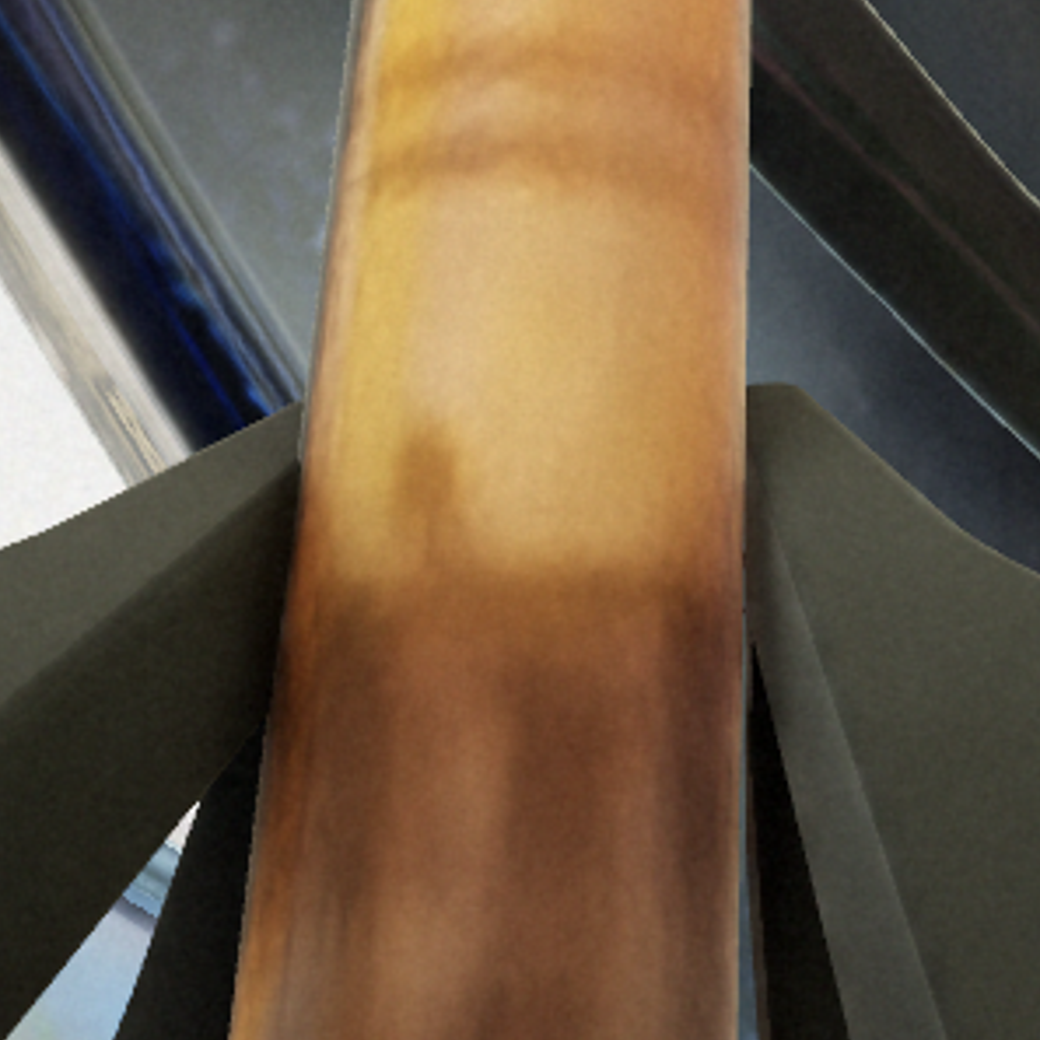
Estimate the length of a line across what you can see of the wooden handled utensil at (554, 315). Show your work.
Actual size ≈ 1.9 cm
Endpoints: (315, 312), (745, 318)
Size in pixels = √((745 - 315)² + (318 - 312)²) = 430 px
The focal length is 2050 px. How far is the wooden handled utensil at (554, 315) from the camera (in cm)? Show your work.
Distance from the camera = focal length · actual size / size in pixels = 2050 · 1.9 / 430 = 9.1 cm
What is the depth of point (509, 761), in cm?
7.8
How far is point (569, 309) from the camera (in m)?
0.087
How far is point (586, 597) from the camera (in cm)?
8.2
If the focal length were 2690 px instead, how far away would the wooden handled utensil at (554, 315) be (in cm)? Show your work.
Distance from the camera = focal length · actual size / size in pixels = 2690 · 1.9 / 430 = 11.9 cm
